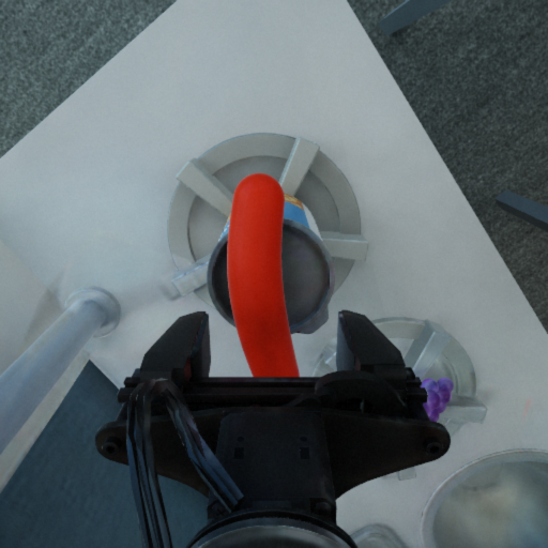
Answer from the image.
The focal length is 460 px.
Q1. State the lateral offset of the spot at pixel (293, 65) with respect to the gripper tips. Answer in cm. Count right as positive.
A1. 1.3

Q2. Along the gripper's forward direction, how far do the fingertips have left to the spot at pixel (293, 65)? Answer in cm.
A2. 13.9

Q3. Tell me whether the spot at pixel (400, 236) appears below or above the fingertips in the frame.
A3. Above.

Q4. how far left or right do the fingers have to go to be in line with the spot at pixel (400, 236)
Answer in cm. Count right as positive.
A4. 8.9

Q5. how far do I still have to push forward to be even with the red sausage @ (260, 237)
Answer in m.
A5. 0.015

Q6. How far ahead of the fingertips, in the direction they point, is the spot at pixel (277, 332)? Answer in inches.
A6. 0.6

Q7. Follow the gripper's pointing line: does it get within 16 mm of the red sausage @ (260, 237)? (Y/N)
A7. N.

